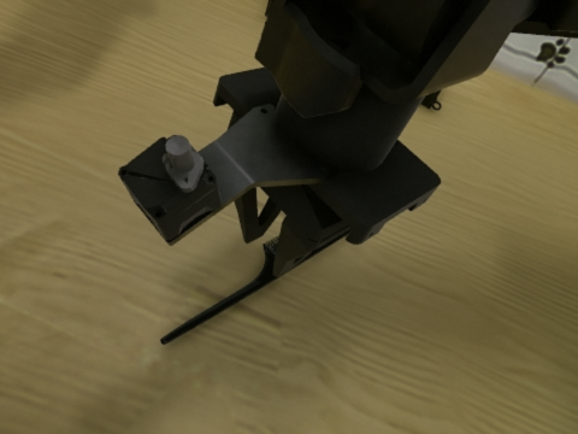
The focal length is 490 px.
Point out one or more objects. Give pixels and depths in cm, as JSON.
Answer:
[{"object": "black tail comb", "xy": [190, 324], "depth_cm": 28.8}]

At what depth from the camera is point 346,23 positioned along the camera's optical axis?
0.635 ft

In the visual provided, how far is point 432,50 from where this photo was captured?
0.167 meters

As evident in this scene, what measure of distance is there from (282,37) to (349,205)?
0.073 m

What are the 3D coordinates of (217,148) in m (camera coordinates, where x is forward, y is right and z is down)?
(0.191, -0.028, -0.027)

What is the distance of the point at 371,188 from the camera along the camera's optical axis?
0.696 ft

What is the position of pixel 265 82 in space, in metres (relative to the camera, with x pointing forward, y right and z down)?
(0.239, -0.012, -0.066)

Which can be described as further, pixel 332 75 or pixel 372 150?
pixel 372 150

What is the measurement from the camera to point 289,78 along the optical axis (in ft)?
0.631

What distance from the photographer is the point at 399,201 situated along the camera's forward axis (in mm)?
213

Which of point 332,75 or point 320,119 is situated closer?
point 332,75

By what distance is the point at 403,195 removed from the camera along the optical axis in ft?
0.711

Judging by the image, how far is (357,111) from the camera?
19.0 centimetres

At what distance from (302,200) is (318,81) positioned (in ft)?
0.185

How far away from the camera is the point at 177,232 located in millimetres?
172

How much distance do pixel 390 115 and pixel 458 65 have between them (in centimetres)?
3.2

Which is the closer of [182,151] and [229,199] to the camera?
[182,151]

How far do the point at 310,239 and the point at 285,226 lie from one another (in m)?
0.014
